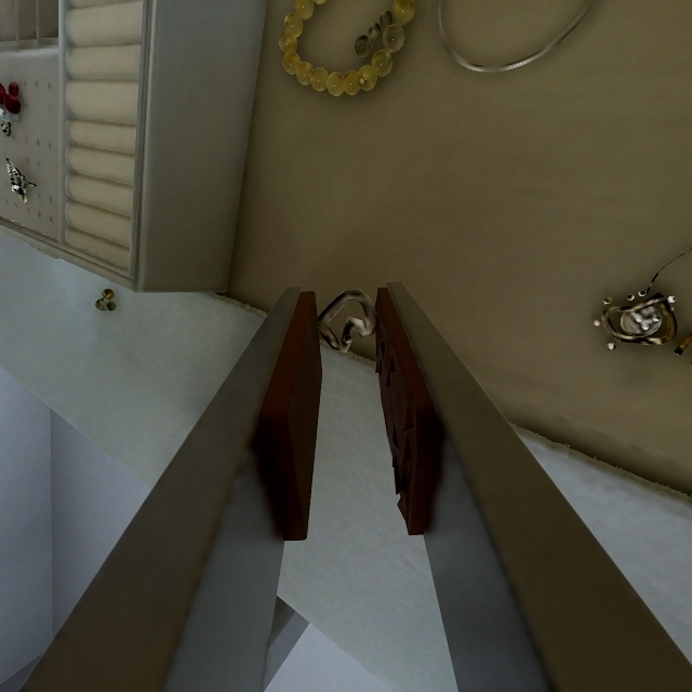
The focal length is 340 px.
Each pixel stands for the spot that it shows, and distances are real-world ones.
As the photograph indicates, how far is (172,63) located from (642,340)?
0.222 meters

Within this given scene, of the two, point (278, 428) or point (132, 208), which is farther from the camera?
point (132, 208)

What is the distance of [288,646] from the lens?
19.64 inches

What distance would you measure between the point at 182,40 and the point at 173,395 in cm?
20.3

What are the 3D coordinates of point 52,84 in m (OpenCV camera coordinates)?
(-0.156, -0.139, 0.181)

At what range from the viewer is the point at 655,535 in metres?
0.123

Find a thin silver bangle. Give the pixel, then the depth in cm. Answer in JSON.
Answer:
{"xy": [465, 62], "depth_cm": 13.8}

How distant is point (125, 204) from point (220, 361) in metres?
0.099

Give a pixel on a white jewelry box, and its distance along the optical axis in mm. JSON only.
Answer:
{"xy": [180, 254], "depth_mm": 183}

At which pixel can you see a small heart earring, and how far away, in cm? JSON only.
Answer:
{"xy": [369, 320], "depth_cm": 7.2}

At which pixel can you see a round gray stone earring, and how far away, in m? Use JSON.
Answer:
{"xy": [637, 325], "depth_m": 0.122}

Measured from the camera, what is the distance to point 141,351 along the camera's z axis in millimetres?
259

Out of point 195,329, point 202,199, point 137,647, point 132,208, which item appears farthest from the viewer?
point 195,329

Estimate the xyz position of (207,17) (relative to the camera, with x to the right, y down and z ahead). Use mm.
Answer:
(-63, -150, 155)

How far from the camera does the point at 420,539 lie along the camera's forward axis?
0.554 ft

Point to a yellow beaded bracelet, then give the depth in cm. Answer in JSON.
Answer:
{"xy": [319, 79], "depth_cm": 16.2}

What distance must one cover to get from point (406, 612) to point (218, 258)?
223 mm

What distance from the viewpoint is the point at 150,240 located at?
0.548ft

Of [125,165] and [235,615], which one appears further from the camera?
[125,165]

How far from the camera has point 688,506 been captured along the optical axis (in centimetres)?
11.8

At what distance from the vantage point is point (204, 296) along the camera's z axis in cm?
21.7

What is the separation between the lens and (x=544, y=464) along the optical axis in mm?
137
